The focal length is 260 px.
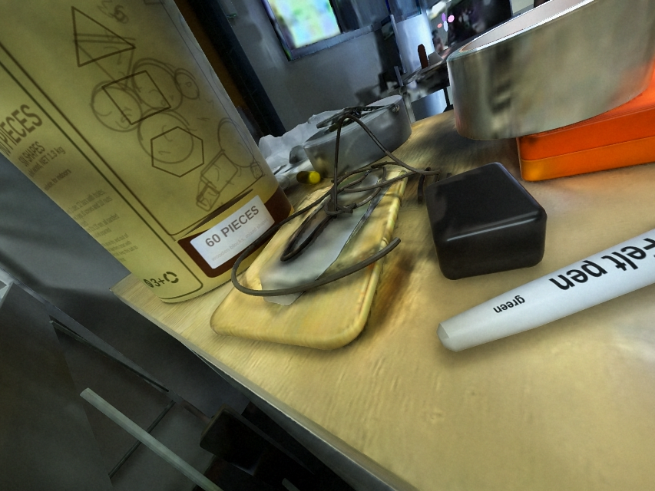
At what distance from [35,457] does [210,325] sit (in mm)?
98

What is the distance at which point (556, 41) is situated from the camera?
11.5 centimetres

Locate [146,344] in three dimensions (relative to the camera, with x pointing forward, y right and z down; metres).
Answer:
(0.971, -0.664, 0.366)

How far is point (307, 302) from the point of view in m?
0.147

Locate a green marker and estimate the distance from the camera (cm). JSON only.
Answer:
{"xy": [567, 288], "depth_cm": 8.5}

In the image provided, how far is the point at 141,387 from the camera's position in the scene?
955 millimetres

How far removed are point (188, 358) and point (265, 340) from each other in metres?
1.150

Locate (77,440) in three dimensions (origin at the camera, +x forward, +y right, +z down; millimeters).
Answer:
(181, -170, 133)

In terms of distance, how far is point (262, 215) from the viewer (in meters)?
0.247

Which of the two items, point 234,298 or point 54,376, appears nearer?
point 234,298

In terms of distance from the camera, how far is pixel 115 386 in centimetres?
90.0

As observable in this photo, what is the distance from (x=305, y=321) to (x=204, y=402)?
127.6 centimetres

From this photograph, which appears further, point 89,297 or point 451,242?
point 89,297

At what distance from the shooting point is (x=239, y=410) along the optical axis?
1.240 metres

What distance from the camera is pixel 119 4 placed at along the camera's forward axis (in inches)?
6.66

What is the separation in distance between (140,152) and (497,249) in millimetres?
226

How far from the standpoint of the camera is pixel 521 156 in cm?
15.4

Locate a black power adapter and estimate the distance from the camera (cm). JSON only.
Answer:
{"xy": [501, 212], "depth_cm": 10.8}

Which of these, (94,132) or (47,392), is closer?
(94,132)

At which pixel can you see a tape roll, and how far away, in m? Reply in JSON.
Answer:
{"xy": [598, 45], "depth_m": 0.112}
